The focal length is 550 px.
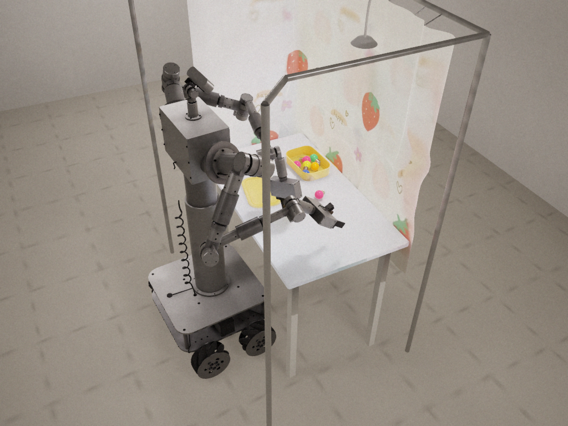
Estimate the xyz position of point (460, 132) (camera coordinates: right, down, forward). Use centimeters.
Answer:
(64.9, -29.6, 200.5)

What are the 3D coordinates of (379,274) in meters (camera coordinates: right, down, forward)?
(0.445, 0.285, 2.539)

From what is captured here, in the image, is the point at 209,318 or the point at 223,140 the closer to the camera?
the point at 223,140

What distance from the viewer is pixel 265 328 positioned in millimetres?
1960

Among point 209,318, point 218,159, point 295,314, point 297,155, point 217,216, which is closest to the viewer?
point 217,216

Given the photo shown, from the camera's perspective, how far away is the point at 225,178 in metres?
2.121

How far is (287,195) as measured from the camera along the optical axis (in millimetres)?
2424

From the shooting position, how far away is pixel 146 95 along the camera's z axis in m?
2.705

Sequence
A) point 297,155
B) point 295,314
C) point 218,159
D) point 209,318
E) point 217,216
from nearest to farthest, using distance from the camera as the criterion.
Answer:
point 217,216
point 218,159
point 295,314
point 209,318
point 297,155

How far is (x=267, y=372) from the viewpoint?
6.993 ft

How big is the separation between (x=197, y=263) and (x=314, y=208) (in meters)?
0.747

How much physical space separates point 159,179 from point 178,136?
945 mm

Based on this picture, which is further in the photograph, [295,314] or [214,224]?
[295,314]

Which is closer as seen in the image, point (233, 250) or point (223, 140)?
point (223, 140)

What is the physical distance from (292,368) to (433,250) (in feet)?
2.965

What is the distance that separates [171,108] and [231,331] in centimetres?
115.3

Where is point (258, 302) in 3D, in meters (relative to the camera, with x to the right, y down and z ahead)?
(-0.128, 0.443, 2.715)

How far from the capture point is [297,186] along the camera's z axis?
2390 mm

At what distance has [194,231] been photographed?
2.491 metres

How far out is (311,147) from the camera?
2.897m

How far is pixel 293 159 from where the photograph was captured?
2891 millimetres

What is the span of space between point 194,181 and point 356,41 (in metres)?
0.859

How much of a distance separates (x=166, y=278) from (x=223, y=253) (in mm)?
385
